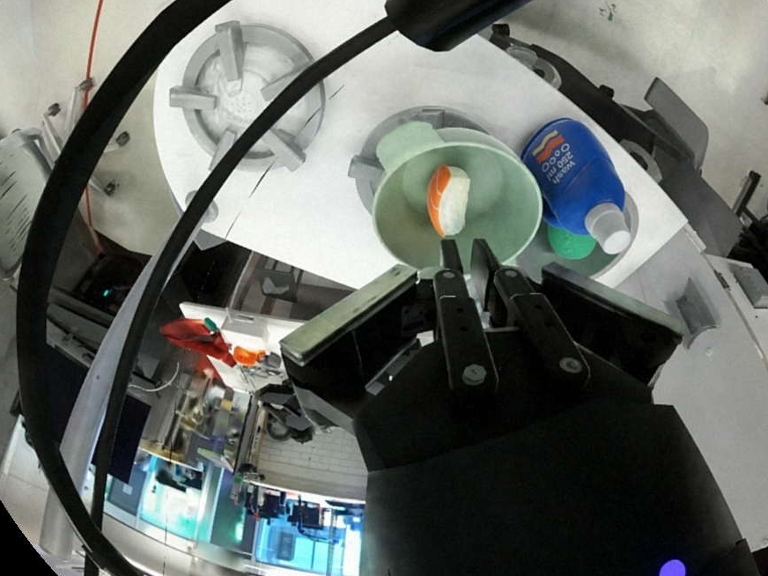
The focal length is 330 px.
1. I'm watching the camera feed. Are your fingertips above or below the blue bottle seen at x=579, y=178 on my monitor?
below
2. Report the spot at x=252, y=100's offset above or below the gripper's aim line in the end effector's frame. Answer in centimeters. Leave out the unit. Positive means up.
9
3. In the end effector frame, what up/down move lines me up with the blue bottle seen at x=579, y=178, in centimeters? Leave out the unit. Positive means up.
4
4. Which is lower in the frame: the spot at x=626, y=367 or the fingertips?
the spot at x=626, y=367
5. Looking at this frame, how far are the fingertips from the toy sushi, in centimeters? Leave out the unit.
8
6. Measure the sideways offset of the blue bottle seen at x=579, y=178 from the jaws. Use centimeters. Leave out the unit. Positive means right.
8
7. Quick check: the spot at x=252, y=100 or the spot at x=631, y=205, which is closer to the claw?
spot at x=252, y=100
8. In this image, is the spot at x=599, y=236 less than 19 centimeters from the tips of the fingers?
yep
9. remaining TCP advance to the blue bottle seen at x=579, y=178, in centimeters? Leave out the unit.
4
